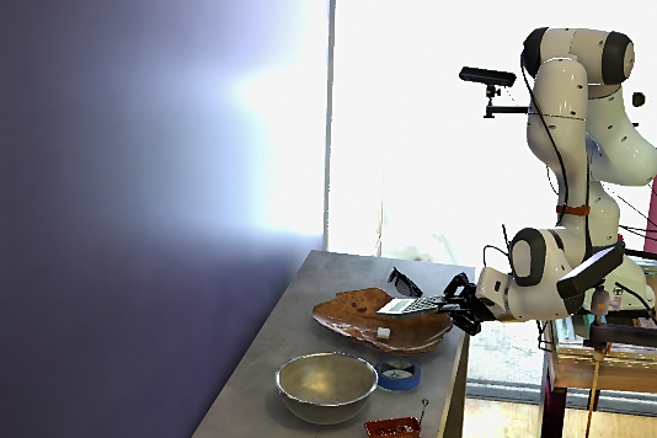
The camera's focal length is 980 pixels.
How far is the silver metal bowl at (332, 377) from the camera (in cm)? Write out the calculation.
Physical size ≈ 18.4 cm
Opposite edges: (277, 388), (375, 388)
Size in pixels = 375 − 277 = 98 px
Depth = focal length × physical size ÷ size in pixels = 980 × 18.4 ÷ 98 = 184.0 cm
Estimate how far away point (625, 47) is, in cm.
185.2
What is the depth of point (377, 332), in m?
2.19
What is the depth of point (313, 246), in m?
2.84
